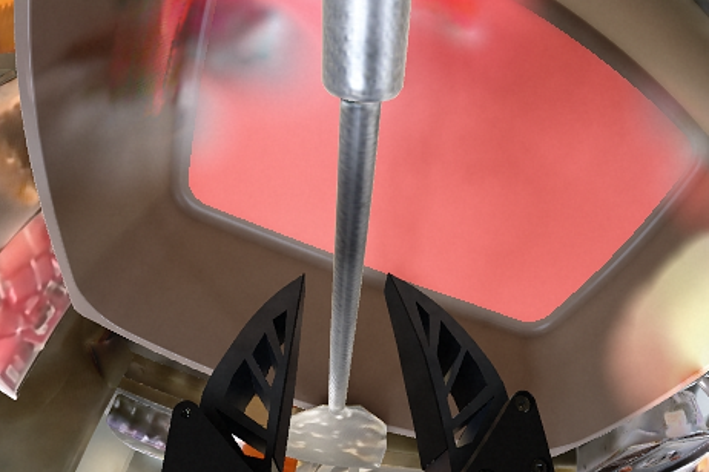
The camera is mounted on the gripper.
- the surface at (427, 144) side relative to gripper (left/right): right
- end effector to the surface at (129, 17) axial: 5 inches
- jaw tips to the surface at (427, 144) forward along the approach axis: 6 inches
